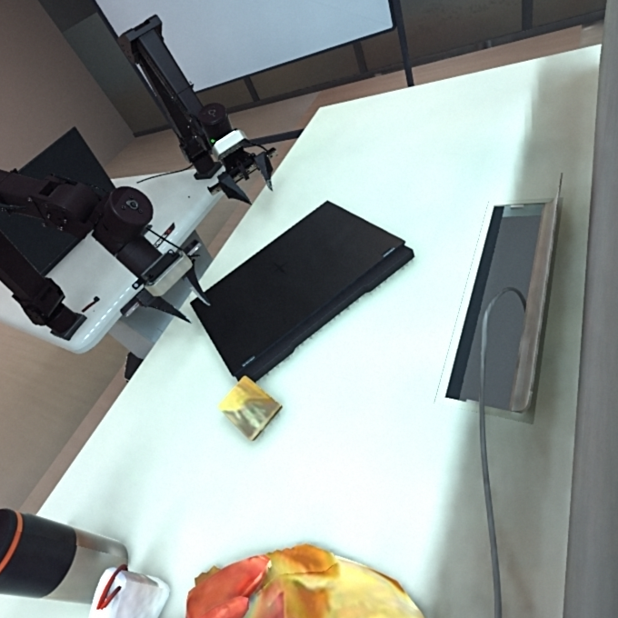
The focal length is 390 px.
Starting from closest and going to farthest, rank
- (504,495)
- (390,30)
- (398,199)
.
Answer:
1. (504,495)
2. (398,199)
3. (390,30)

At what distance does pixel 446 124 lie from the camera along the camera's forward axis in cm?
88.8

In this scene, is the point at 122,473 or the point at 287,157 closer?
the point at 122,473

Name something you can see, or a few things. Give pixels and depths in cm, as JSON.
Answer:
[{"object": "cylindrical container", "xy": [28, 564], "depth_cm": 39.3}, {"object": "dark laptop", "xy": [331, 239], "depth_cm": 73.7}, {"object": "yellow block", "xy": [247, 411], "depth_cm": 55.3}, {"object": "grey cable", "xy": [498, 599], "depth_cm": 33.9}]

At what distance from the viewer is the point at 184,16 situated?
1939 mm

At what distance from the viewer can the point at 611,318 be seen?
0.219 metres

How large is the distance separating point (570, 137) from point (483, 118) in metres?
0.193

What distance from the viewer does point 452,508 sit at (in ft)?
1.363

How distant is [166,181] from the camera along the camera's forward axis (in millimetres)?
1311

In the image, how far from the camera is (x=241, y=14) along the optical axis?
6.006 feet

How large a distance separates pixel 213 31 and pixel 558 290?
210.7cm

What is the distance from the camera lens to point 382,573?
0.398 meters

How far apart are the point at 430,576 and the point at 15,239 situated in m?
1.257

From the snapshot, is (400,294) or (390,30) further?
(390,30)

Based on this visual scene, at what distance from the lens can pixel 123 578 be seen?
41.0 cm

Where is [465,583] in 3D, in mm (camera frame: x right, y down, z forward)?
(147, 258, 372)

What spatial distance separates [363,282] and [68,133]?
3.423 feet

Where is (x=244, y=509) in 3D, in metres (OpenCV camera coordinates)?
(-0.083, 0.255, 0.496)
